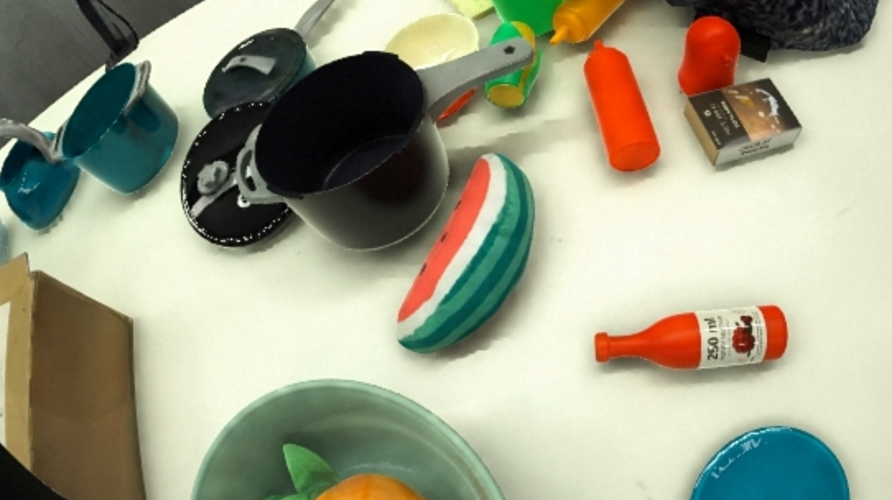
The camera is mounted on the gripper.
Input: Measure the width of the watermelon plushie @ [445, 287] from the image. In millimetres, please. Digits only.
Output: 53
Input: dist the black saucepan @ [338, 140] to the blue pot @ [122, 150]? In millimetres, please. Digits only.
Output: 220
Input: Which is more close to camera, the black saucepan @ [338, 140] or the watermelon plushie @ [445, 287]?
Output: watermelon plushie
